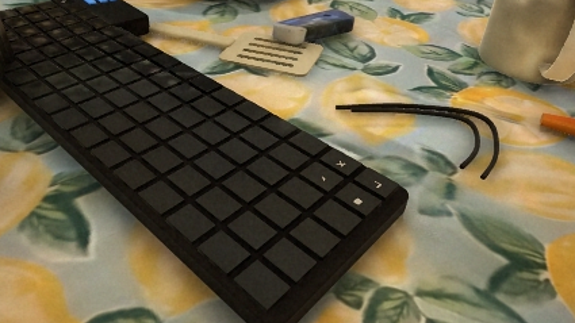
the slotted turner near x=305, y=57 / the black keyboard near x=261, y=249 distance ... 21.7 centimetres
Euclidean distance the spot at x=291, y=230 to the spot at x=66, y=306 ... 10.2 centimetres
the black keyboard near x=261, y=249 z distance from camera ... 20.1 centimetres
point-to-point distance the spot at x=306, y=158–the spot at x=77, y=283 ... 12.8 centimetres
